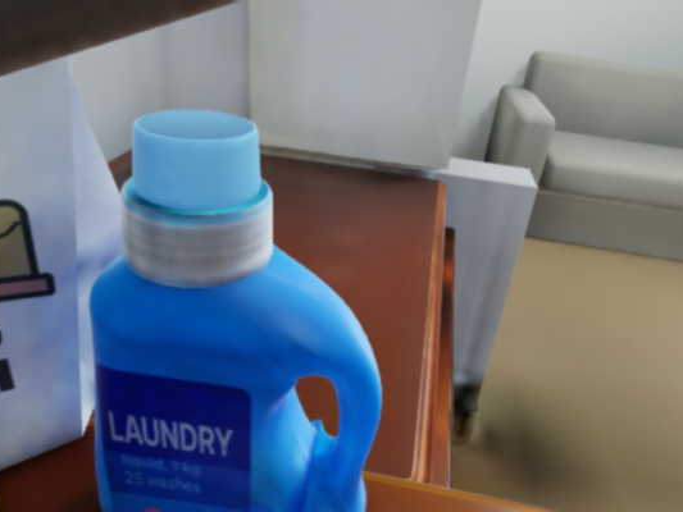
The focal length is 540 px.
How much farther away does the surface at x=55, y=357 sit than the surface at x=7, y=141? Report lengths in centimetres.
6.5

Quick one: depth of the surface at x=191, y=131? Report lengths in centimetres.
20.6

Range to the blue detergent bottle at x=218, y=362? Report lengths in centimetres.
23.2

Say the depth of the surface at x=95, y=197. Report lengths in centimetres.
34.4

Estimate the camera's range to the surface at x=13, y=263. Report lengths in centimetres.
27.6

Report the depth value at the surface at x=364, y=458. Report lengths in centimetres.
27.9

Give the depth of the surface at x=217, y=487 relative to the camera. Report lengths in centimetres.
27.0

